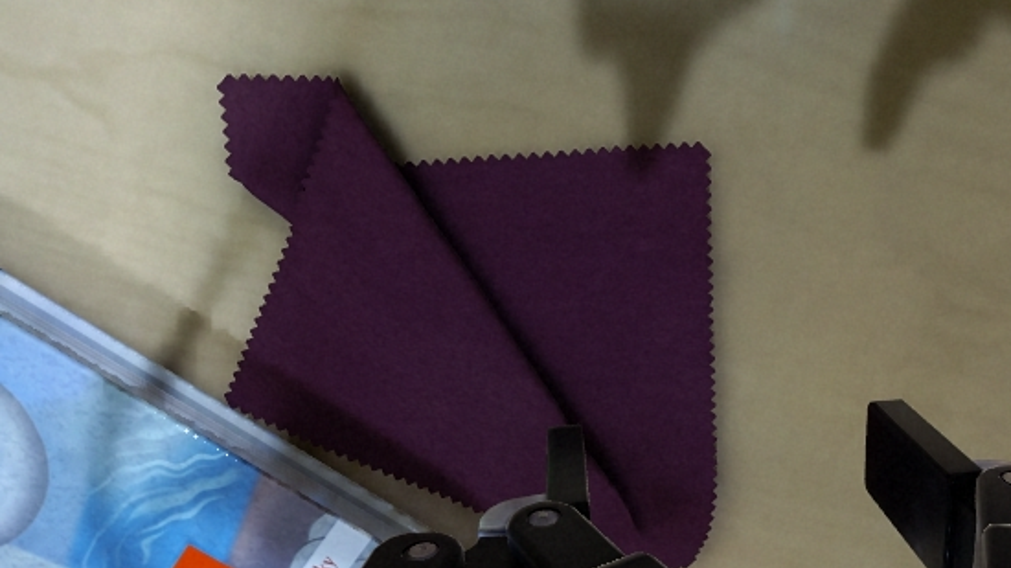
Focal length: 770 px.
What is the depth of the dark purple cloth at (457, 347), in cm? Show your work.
Physical size ≈ 11.4 cm
Edges: (431, 494), (492, 154)
Size in the image = √((492 - 431)² + (494 - 154)²) = 345 px
Depth = focal length × physical size / size in the image = 770 × 11.4 / 345 = 25.4 cm
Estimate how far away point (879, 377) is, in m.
0.259
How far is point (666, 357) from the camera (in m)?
0.251
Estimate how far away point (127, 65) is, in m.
0.220
